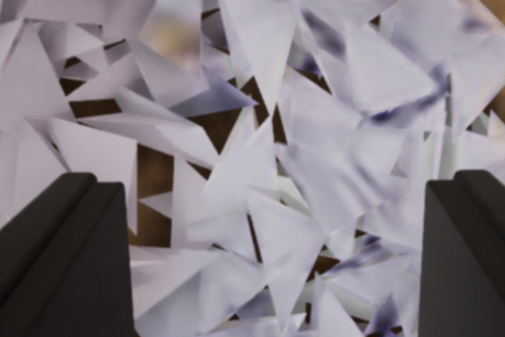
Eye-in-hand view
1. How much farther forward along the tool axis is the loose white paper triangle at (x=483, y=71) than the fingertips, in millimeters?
That'd be 55 millimeters.
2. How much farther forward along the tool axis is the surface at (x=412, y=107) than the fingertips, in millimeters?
That'd be 51 millimeters.
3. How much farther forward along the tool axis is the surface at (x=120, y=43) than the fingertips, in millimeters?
That'd be 53 millimeters.
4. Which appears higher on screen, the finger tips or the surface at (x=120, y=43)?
The surface at (x=120, y=43) is higher in the image.
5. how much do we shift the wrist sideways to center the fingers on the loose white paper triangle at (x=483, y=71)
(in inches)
1.5 inches to the right, roughly.
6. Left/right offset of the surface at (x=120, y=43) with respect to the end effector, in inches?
1.1 inches to the left or so.
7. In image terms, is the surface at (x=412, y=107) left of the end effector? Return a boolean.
false
